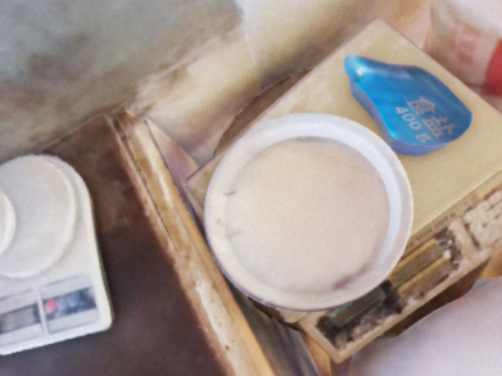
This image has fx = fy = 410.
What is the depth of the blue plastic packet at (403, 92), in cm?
42.5
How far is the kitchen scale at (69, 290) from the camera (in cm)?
47.0
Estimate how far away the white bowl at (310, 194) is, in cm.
40.2
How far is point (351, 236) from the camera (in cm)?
41.1
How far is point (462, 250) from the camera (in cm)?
48.6
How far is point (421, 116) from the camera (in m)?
0.41
